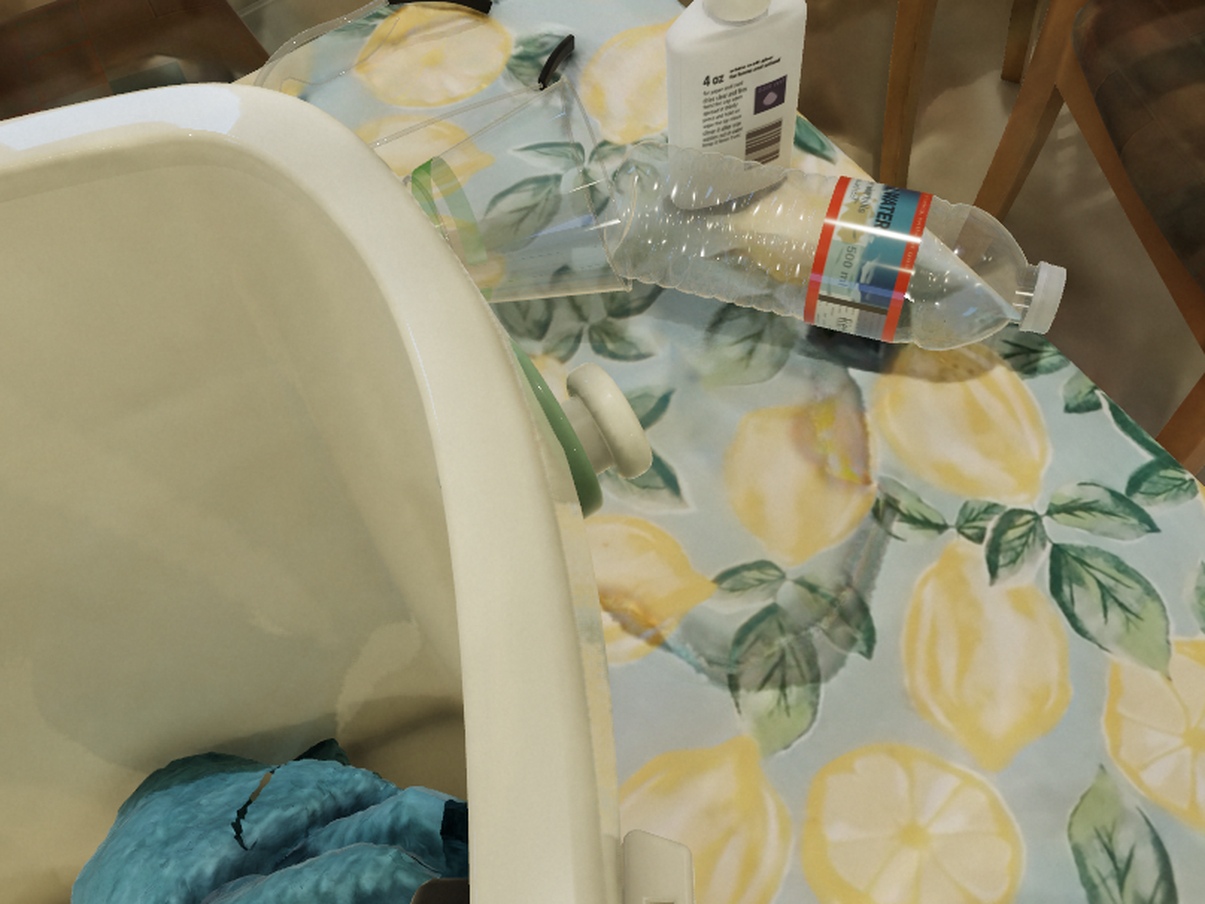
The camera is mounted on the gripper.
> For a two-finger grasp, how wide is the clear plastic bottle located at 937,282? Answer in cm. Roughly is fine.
6 cm, roughly.
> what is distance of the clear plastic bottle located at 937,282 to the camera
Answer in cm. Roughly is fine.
44 cm, roughly.
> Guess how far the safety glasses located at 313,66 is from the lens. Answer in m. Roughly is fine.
Roughly 0.58 m from the viewpoint.
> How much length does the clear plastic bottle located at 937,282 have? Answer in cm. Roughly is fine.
Looks like 18 cm.
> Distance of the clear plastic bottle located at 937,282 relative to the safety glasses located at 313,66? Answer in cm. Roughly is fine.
About 35 cm apart.
